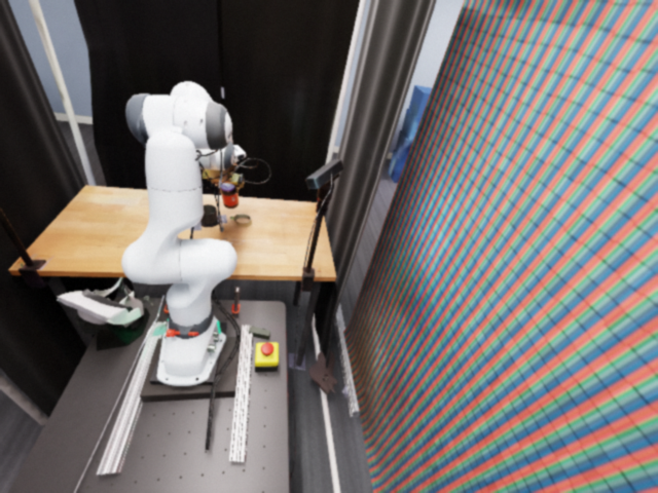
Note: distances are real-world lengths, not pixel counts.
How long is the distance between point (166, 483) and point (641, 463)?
92.8cm

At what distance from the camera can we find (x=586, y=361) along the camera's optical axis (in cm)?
50.8

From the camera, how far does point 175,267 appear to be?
0.704 meters

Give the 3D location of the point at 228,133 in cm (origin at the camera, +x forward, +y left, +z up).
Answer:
(70.4, 23.2, 26.3)

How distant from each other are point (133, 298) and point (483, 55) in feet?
4.299

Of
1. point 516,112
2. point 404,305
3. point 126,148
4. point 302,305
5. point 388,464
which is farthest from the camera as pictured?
point 302,305

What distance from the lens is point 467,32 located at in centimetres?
86.6

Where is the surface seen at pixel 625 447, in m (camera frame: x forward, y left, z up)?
(0.449, -0.438, -0.297)

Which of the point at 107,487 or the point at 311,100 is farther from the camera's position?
the point at 311,100

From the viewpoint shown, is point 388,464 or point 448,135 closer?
point 448,135

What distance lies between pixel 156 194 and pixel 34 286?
926mm

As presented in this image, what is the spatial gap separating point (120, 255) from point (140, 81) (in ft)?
2.911

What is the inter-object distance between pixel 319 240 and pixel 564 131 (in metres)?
1.081

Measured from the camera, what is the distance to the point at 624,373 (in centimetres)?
45.5

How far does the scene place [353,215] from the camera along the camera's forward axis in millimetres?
1253

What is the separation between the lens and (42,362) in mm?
1291

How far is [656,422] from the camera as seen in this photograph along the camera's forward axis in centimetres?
41.6

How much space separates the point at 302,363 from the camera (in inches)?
75.81

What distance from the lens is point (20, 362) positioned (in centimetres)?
113.6

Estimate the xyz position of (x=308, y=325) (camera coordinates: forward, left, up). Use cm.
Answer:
(162.7, 10.7, -42.1)

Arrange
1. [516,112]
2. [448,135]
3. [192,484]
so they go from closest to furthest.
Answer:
[516,112], [192,484], [448,135]

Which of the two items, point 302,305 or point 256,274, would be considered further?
point 302,305

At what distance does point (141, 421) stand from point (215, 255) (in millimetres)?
516
